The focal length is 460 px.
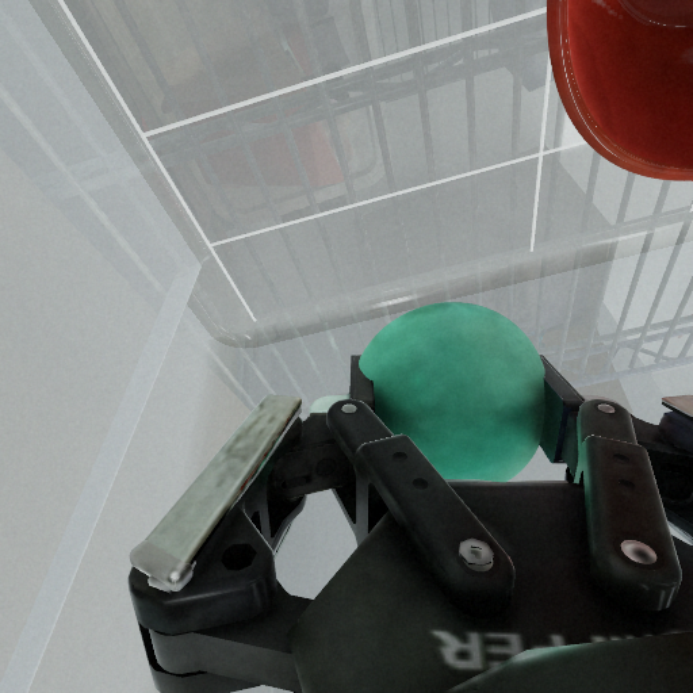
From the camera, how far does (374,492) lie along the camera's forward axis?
10.1 centimetres

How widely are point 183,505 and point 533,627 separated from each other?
0.201 feet

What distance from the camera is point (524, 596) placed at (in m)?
0.07

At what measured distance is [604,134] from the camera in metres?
0.15

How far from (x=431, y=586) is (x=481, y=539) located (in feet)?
0.04

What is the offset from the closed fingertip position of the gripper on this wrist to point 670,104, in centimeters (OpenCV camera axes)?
(8.8, -10.3, 0.2)

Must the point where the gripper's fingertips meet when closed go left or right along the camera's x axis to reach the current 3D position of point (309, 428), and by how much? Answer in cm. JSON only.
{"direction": "left", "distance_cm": 4.6}

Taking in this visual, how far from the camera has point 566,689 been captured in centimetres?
3.9

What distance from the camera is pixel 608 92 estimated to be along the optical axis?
16.6cm

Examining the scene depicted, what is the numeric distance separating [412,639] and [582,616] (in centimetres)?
2.6

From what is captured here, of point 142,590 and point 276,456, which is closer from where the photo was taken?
point 142,590

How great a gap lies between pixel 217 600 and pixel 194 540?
1.0 centimetres

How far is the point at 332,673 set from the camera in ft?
0.20

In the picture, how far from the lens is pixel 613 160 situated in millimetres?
160

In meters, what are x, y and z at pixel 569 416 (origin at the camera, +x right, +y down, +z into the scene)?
(0.064, 0.020, 0.131)

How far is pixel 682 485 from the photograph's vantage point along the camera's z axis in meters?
0.12

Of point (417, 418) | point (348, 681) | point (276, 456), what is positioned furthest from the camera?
point (417, 418)

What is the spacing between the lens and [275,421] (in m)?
0.11

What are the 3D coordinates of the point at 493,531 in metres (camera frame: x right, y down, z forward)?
(0.027, 0.034, 0.085)

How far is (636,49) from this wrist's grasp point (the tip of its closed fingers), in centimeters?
14.3

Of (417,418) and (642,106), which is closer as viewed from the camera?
(417,418)

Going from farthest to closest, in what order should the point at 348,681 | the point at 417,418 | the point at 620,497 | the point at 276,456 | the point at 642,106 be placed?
the point at 642,106 > the point at 417,418 > the point at 276,456 > the point at 620,497 > the point at 348,681

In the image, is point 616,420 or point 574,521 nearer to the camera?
point 574,521

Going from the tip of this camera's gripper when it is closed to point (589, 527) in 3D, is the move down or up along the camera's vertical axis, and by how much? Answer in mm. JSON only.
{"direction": "down", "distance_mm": 22}

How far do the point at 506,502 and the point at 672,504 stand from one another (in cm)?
6.0

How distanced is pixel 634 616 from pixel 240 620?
61 mm

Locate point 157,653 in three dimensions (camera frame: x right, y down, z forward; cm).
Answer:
(-3.2, 5.2, 7.7)
